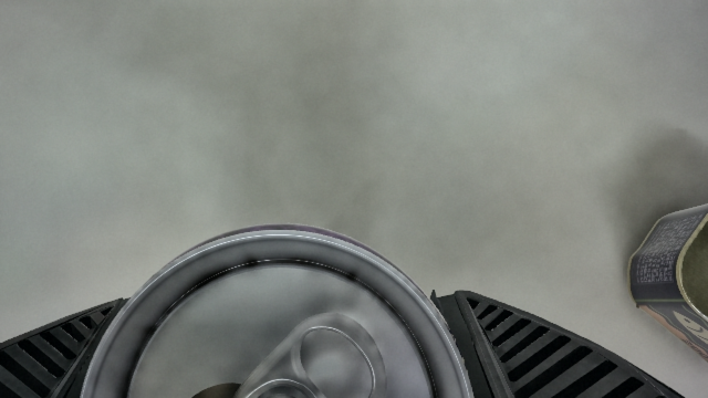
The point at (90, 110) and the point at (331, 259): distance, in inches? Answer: 9.0 inches
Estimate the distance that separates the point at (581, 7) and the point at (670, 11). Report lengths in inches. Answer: 1.8 inches
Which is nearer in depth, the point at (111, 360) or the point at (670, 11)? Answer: the point at (111, 360)
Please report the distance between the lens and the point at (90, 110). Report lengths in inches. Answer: 10.8 inches
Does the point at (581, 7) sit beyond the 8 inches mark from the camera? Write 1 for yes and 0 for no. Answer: 1
